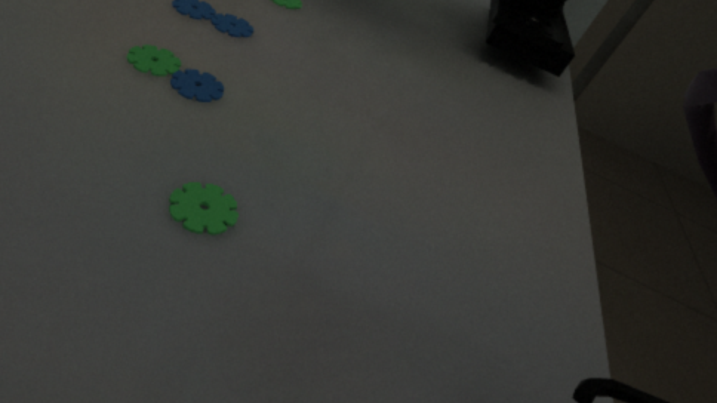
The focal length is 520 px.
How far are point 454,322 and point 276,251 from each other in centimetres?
9.1

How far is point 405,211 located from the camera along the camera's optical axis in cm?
30.4

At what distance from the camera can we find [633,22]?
82.6 centimetres

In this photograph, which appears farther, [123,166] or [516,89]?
[516,89]

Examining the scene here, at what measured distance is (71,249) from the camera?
19.9 centimetres

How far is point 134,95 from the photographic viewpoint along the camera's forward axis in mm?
281

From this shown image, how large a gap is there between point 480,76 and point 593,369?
0.303 m

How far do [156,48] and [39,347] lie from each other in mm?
213

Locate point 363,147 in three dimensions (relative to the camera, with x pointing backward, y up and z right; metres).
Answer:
(-0.335, 0.035, 0.002)

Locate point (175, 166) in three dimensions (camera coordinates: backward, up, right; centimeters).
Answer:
(-25.5, 1.8, -9.3)

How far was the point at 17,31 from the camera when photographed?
0.280 metres

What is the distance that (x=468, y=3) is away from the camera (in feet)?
2.198

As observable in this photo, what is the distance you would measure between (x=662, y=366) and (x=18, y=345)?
1.679 m

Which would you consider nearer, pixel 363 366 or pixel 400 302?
pixel 363 366

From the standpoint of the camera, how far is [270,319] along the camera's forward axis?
215 mm

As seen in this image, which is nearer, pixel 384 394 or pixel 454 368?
pixel 384 394

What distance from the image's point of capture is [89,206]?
0.216 meters
